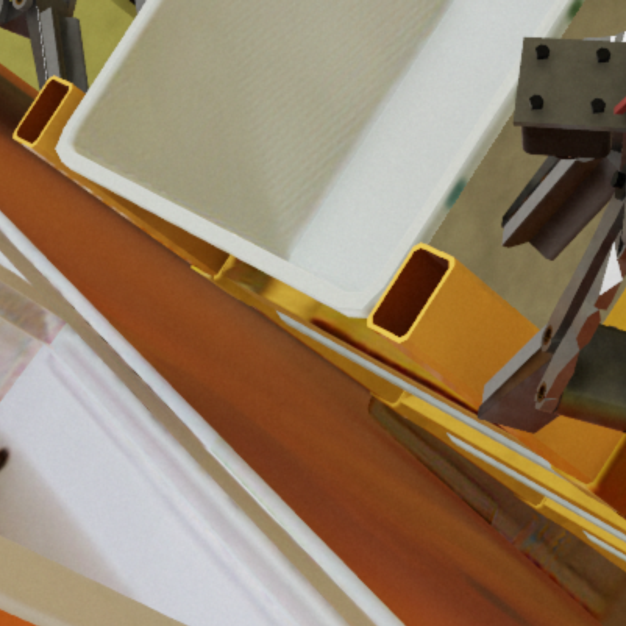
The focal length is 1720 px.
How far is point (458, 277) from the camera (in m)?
0.566
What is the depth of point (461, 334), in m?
0.577
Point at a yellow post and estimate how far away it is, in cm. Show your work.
Pixel: (425, 300)
Edges: (418, 365), (481, 281)
Apparent size = √((481 − 418)² + (365 − 281)²) = 105 px
Physical size ≈ 3.6 cm
Distance = focal length × physical size ÷ apparent size = 1720 × 3.6 ÷ 105 = 59.0 cm
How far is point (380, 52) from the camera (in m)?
0.816
